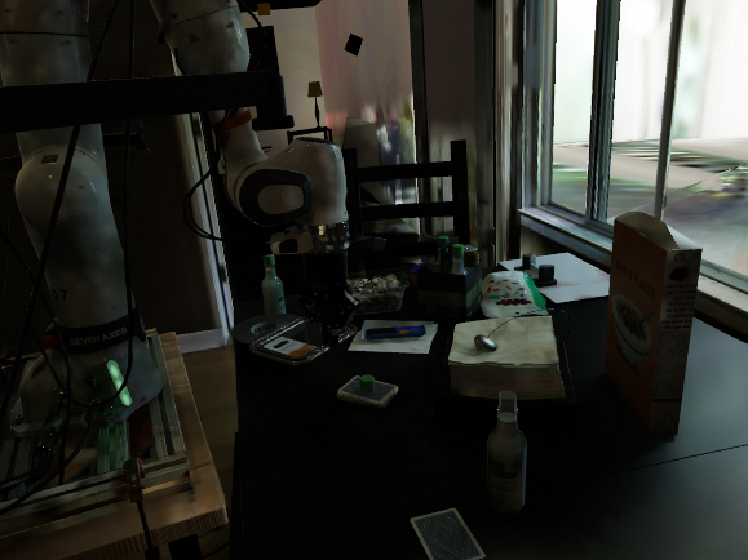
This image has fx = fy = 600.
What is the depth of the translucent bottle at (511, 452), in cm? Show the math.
Physical size ~ 4.7 cm
Endpoints: (487, 452), (526, 452)
Size in the image = 526 - 487 = 39 px
Depth = focal length * physical size / size in the image = 600 * 4.7 / 39 = 72.3 cm
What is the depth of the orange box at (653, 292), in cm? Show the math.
Physical size ~ 31.3 cm
Endpoints: (643, 428), (659, 219)
Size in the image = sqrt((659 - 643)**2 + (428 - 219)**2) = 210 px
Depth = focal length * physical size / size in the image = 600 * 31.3 / 210 = 89.4 cm
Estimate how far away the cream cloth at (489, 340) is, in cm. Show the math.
Physical size ~ 16.5 cm
Endpoints: (453, 340), (555, 340)
Size in the image = 555 - 453 = 102 px
Depth = focal length * physical size / size in the image = 600 * 16.5 / 102 = 97.1 cm
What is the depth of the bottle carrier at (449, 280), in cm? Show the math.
Physical size ~ 17.4 cm
Endpoints: (449, 241), (449, 319)
Size in the image = 319 - 241 = 78 px
Depth = focal length * physical size / size in the image = 600 * 17.4 / 78 = 133.8 cm
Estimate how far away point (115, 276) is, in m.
0.864
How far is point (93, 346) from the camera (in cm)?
86.5
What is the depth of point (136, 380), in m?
0.909
